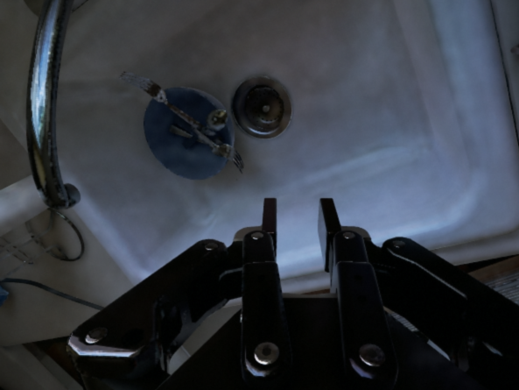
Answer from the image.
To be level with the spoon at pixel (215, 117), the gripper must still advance 14.5 in.
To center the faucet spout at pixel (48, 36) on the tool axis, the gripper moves 8.5 in left and 3.8 in up.
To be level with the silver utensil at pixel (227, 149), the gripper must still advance 14.6 in.
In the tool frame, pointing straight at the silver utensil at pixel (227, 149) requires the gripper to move down.
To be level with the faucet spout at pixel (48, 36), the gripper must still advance 6.1 in.
